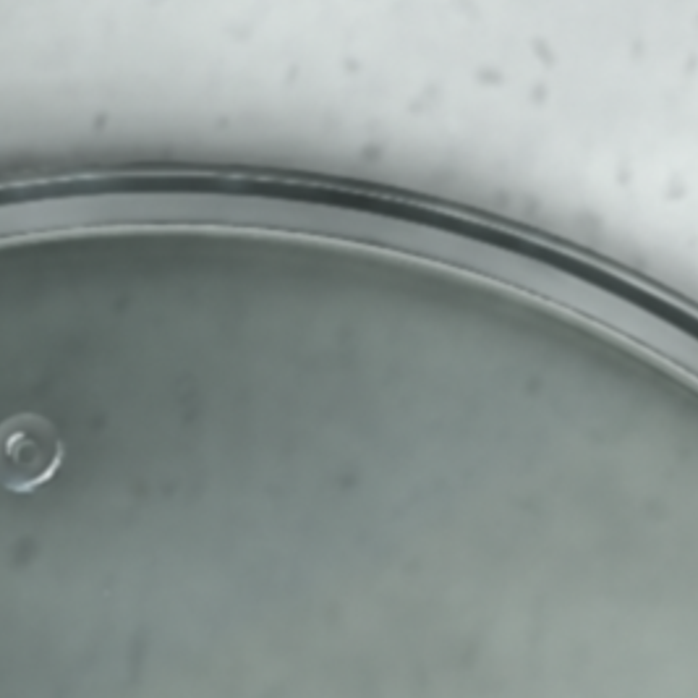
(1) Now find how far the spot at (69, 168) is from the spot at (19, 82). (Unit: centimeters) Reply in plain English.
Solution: It's about 2.1 centimetres.
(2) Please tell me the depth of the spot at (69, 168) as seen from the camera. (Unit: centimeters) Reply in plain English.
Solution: The camera is 23.7 centimetres from the spot at (69, 168).
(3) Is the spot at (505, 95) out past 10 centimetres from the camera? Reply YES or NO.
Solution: YES.
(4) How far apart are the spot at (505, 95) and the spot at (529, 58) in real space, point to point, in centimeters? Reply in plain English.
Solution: Estimated: 0.6 centimetres.
